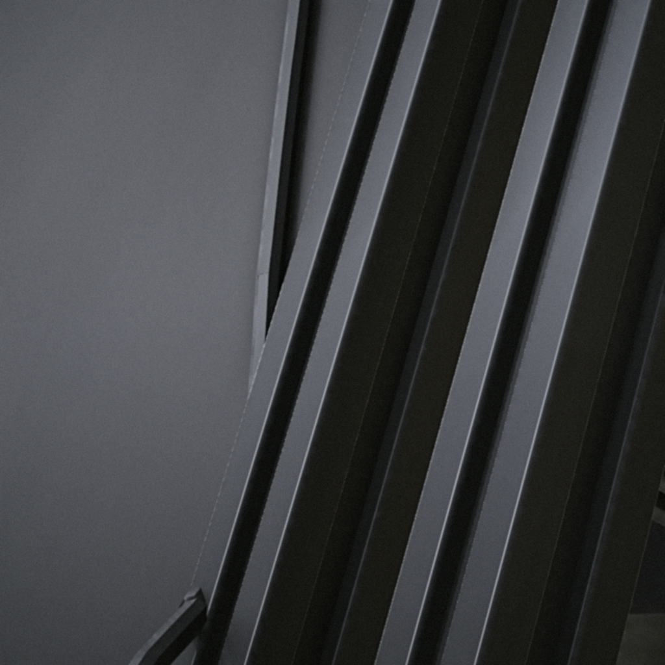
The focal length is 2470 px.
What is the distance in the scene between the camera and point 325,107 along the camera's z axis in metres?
0.597

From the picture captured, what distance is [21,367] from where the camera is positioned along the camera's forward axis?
677 mm

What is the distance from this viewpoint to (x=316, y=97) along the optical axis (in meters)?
0.602

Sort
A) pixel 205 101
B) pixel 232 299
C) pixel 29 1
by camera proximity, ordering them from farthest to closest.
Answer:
pixel 29 1 → pixel 205 101 → pixel 232 299

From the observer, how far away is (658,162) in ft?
1.510

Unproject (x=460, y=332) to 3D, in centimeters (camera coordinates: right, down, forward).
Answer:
(2.7, 0.0, 51.4)

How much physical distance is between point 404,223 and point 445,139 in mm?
26

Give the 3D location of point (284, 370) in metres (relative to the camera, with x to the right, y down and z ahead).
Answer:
(-0.010, 0.008, 0.512)

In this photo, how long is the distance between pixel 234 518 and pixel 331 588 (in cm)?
2.5

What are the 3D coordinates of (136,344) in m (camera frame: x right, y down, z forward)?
(-0.050, 0.003, 0.626)

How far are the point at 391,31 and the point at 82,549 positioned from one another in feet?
0.508

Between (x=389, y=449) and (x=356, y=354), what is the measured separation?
21 mm

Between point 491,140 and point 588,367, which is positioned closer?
point 588,367

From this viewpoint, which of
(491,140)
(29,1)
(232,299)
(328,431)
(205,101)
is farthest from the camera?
(29,1)

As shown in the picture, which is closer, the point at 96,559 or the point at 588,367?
the point at 588,367

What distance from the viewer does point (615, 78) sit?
17.95 inches

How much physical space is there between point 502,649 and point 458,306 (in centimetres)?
11.2

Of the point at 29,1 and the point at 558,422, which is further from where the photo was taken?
the point at 29,1

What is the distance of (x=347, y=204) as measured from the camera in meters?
0.526

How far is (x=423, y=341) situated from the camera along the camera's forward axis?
1.671ft

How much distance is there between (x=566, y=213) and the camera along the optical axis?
17.73 inches

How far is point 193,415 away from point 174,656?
119 millimetres

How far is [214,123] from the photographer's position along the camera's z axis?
0.643 metres
